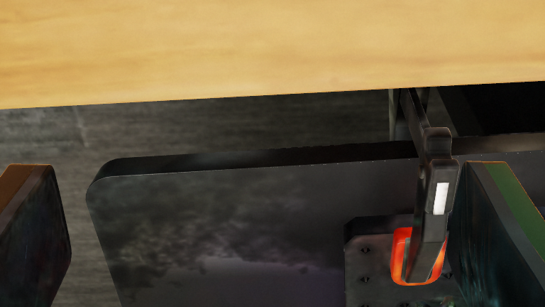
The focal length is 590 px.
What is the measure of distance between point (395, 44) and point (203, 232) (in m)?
0.16

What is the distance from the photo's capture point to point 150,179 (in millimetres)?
336

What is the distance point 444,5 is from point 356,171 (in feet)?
0.34

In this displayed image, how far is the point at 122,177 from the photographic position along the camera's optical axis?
1.100ft

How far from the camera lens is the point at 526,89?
0.51 m

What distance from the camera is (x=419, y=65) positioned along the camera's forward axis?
0.30 metres

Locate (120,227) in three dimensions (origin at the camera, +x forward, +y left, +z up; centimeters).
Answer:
(35.7, 9.2, -4.5)

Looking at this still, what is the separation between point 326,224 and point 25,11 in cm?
20.1

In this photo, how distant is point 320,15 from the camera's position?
0.925 feet

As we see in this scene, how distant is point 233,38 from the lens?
0.29m

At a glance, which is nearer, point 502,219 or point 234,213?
point 502,219

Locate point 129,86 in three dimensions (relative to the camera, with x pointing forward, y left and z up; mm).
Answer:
(305, 74, 35)

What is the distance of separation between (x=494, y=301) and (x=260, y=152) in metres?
0.26

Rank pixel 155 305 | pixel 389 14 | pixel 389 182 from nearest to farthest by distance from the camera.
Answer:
1. pixel 389 14
2. pixel 389 182
3. pixel 155 305

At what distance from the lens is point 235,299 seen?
394 mm

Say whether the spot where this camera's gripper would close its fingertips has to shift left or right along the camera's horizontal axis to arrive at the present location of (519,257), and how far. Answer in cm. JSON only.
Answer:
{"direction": "right", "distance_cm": 3.6}

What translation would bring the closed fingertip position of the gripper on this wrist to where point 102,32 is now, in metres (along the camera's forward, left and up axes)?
(0.174, 0.080, 0.065)

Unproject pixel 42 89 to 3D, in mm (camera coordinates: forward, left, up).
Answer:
(306, 120, 33)

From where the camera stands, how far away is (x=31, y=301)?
0.300 ft

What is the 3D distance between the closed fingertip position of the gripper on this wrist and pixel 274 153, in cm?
22.8

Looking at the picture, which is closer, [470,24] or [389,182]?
[470,24]

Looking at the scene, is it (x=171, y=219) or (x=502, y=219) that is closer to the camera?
(x=502, y=219)

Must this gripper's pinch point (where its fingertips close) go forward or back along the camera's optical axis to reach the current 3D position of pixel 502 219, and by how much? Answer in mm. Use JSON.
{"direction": "back", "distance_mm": 28}

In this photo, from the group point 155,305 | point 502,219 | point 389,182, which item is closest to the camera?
point 502,219

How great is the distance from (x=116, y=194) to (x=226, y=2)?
13.4 centimetres

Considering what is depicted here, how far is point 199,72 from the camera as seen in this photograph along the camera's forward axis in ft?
0.98

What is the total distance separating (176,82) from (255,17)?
0.05 m
